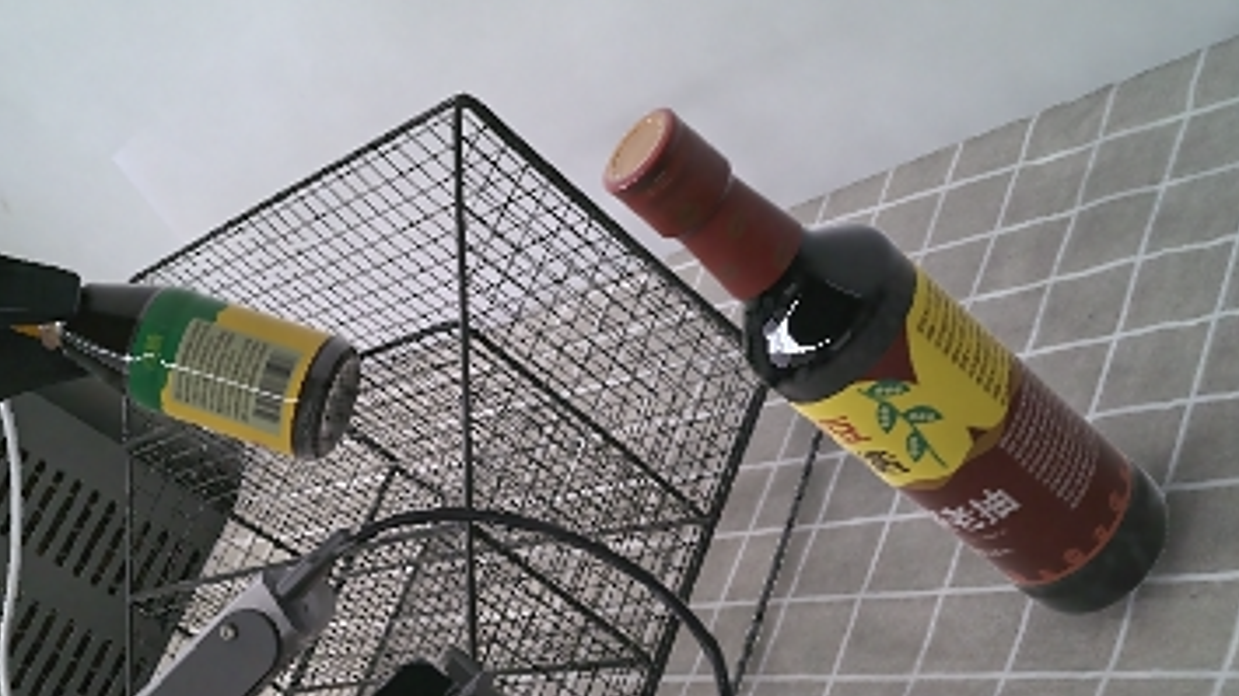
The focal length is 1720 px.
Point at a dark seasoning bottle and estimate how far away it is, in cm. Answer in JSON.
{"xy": [1016, 466], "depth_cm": 57.6}
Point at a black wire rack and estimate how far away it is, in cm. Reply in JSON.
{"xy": [488, 124], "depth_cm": 71.9}
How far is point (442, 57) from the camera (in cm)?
95.0
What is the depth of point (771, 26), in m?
0.84
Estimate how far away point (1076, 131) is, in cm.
80.1
